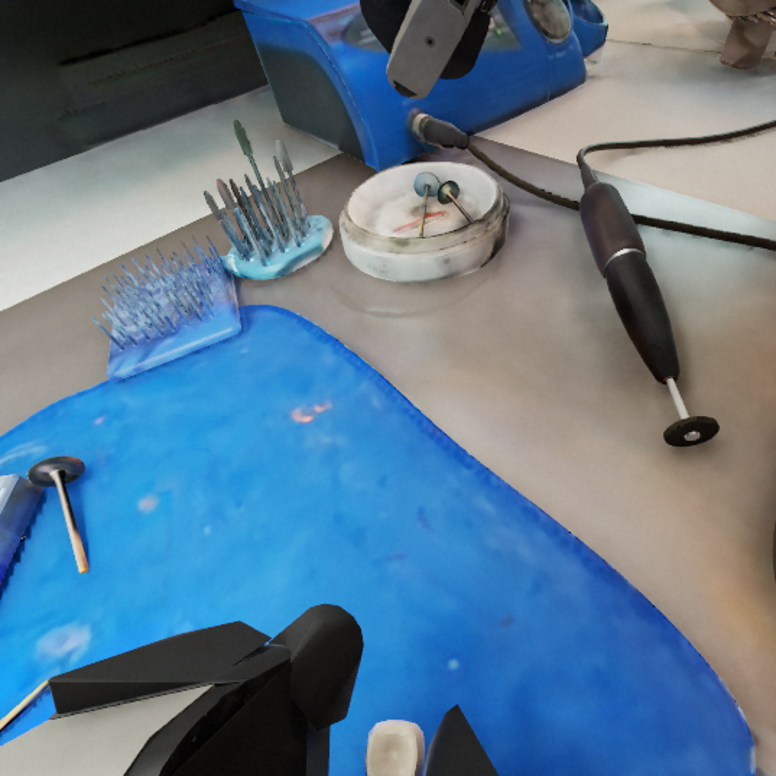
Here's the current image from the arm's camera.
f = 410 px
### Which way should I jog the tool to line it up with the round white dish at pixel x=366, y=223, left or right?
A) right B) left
B

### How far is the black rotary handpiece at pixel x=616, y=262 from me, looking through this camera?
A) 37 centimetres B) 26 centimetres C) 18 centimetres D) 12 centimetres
C

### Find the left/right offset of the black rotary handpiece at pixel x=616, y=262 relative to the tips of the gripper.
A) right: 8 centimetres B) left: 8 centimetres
A

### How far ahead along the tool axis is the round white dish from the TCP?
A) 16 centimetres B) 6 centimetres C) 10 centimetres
A

